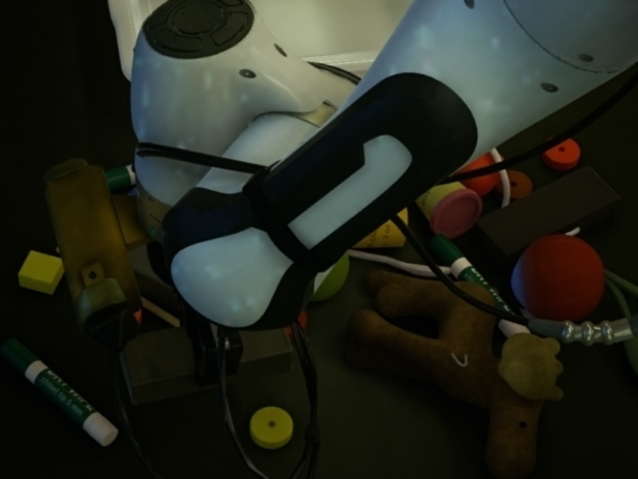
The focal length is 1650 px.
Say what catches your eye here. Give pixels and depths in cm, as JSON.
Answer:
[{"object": "yellow block", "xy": [39, 278], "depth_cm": 136.8}, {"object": "brown plush toy", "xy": [395, 351], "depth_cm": 133.2}, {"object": "yellow disc", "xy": [268, 423], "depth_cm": 129.6}]

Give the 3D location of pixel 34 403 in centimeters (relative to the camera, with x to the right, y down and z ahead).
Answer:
(-22.6, 13.0, 130.9)

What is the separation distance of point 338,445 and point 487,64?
54.2 centimetres

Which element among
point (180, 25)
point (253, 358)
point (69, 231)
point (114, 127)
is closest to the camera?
point (180, 25)

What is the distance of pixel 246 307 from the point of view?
963mm

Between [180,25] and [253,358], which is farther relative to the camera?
[253,358]

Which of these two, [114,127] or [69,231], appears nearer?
[69,231]

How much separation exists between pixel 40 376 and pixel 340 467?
248mm

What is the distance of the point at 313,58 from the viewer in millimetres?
1426

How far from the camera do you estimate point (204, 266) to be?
37.61 inches

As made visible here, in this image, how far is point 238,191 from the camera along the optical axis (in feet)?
3.104

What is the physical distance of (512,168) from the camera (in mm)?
1498

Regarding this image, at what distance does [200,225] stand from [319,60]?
50.3 centimetres

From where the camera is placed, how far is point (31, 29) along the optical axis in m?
1.580

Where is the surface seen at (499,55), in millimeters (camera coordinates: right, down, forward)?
(90, -92, 819)

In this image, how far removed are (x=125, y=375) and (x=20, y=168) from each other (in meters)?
0.280

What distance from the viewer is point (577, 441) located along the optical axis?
4.309 ft

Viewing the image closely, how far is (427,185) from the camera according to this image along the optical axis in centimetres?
86.2
